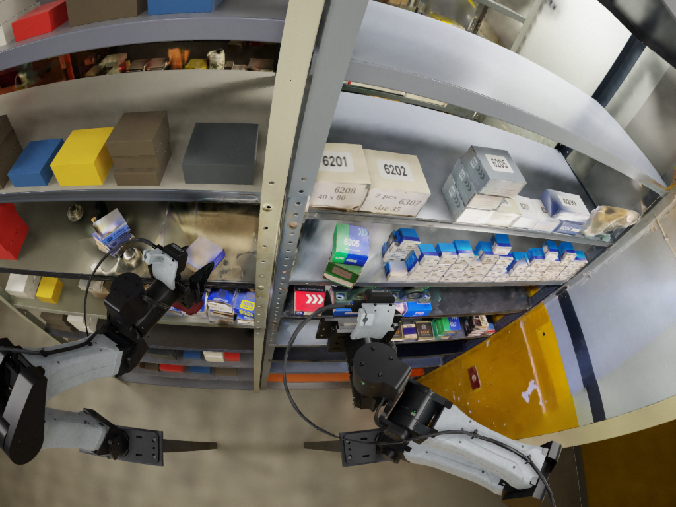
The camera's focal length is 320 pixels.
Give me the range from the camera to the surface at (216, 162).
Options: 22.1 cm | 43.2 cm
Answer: 43.2 cm
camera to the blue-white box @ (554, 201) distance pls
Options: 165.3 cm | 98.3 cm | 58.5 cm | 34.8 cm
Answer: 58.5 cm
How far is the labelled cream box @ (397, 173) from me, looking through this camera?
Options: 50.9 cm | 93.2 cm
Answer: 50.9 cm
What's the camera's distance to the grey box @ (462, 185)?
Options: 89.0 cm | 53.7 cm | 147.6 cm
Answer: 53.7 cm
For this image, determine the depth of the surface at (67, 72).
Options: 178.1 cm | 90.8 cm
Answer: 90.8 cm
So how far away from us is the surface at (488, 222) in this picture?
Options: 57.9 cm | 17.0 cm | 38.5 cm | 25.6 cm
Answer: 57.9 cm
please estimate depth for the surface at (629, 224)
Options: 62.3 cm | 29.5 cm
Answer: 62.3 cm
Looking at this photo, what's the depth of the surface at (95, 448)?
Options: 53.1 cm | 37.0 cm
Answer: 37.0 cm
